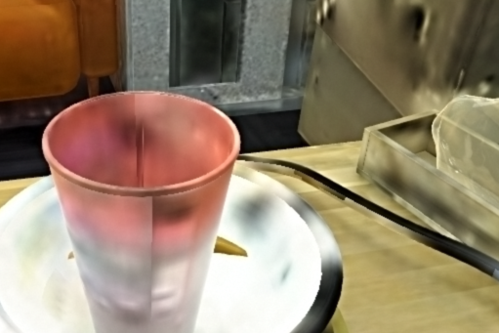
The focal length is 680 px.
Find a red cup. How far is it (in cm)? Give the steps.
Location: (130, 182)
Endpoints: (126, 91), (194, 328)
Span in the image = √((194 − 126)² + (328 − 91)²) = 247 px
Physical span ≈ 11.9 cm
Distance from the camera = focal length × physical span / span in the image = 680 × 11.9 / 247 = 32.8 cm
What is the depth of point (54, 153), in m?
0.29
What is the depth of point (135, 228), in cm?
26.8
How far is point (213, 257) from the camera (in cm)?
39.0
